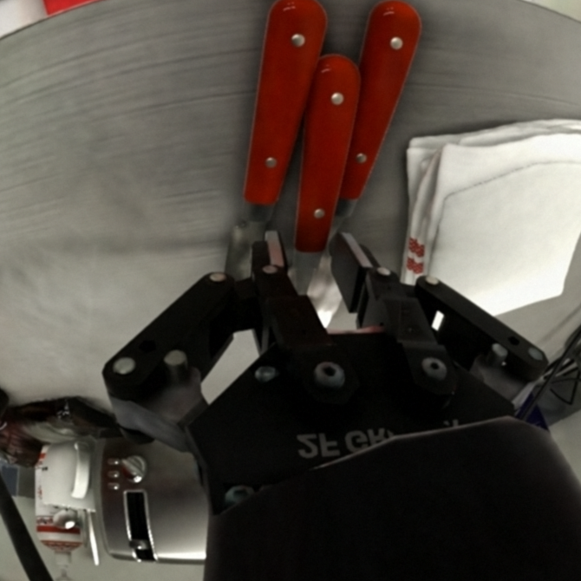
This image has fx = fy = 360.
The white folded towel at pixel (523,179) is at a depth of 14 centimetres.
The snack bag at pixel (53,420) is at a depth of 31 centimetres.
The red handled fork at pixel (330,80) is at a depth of 11 centimetres.
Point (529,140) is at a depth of 12 centimetres.
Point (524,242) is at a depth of 18 centimetres.
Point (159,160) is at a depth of 13 centimetres.
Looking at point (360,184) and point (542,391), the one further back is point (542,391).
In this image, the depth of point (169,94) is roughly 11 centimetres.
